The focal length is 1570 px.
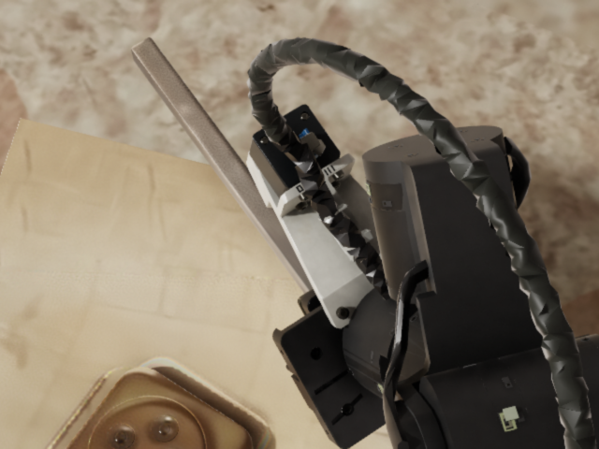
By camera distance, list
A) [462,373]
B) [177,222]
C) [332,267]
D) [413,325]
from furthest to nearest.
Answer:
[177,222]
[332,267]
[413,325]
[462,373]

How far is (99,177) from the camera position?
0.886 metres

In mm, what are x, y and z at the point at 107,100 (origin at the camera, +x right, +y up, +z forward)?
(-138, 89, 1127)

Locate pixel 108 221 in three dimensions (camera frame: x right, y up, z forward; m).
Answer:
(-0.107, 0.002, 0.873)

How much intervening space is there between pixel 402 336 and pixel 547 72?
1.911 feet

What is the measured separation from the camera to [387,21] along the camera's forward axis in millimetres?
1156

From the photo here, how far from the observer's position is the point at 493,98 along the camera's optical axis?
1.125 meters

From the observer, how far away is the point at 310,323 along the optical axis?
27.58 inches

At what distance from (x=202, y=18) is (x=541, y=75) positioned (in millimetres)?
252

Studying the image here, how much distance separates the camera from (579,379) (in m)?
0.477

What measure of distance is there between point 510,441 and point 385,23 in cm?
65.7

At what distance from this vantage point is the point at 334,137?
3.646 feet

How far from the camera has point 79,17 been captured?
116.0 cm

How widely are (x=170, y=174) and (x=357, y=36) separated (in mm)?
308

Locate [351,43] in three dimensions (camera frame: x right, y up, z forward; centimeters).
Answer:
(3.8, 13.3, 114.7)

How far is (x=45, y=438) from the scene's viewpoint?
81.6 centimetres

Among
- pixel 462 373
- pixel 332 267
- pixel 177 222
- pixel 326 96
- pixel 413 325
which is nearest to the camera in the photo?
pixel 462 373

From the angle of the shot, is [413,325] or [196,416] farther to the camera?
[196,416]

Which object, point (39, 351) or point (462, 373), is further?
point (39, 351)

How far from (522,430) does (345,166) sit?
7.50 inches

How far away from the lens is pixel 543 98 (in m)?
1.124

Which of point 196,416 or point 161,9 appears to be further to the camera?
point 161,9

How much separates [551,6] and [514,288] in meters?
0.609
